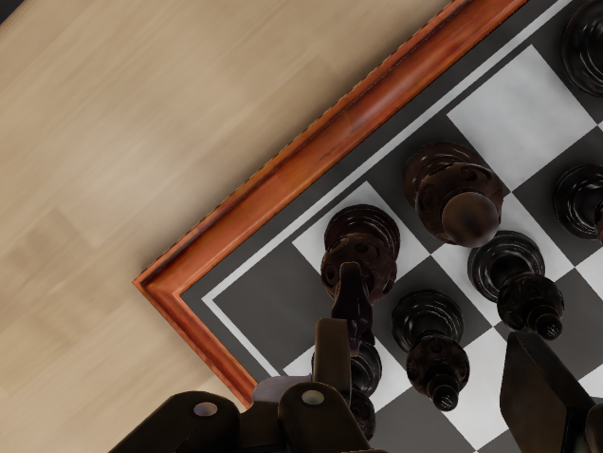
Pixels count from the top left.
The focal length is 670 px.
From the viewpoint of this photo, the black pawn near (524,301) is 22 cm away.
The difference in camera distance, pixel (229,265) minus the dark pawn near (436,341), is 5 cm.
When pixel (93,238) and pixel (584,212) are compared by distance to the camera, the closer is pixel (584,212).
